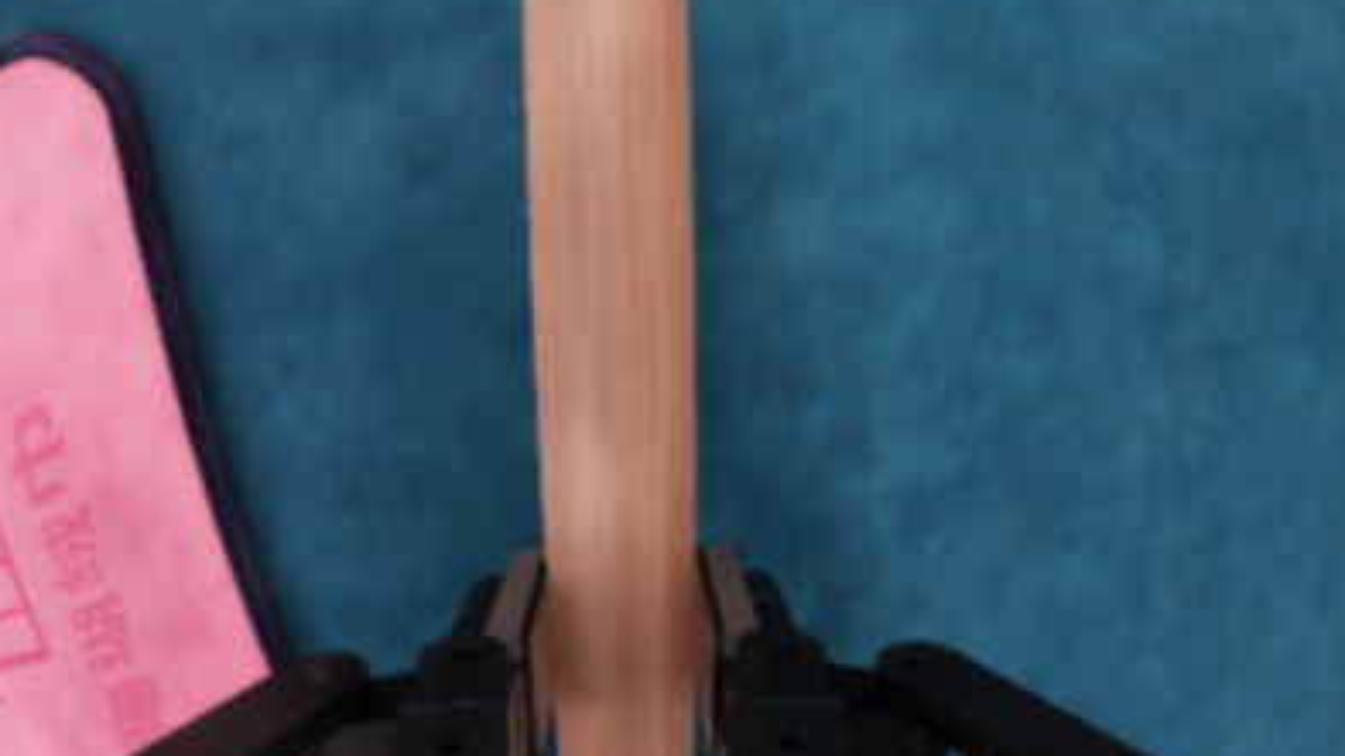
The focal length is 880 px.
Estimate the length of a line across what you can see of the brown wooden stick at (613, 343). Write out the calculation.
Actual size ≈ 2.4 cm
Edge pixels: (534, 346), (694, 341)
Size in pixels = sqrt((694 - 534)^2 + (346 - 341)^2) = 160 px
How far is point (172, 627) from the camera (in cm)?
21.6
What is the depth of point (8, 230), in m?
0.189
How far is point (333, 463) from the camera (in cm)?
21.1
